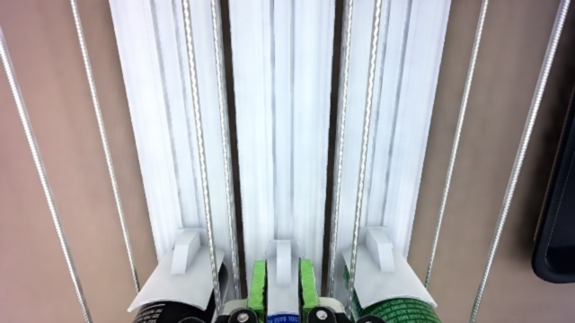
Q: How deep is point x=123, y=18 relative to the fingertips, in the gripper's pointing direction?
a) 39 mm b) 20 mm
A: a
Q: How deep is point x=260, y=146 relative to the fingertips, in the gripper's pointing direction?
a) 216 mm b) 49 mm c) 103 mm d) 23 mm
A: b
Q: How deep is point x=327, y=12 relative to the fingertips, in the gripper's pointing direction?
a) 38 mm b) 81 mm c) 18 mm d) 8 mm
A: a
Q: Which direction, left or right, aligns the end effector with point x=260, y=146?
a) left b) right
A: a
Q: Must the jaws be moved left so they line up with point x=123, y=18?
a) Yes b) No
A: a
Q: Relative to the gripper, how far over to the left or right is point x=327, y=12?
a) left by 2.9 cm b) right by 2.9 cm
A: b
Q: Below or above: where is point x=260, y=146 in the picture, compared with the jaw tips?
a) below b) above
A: b
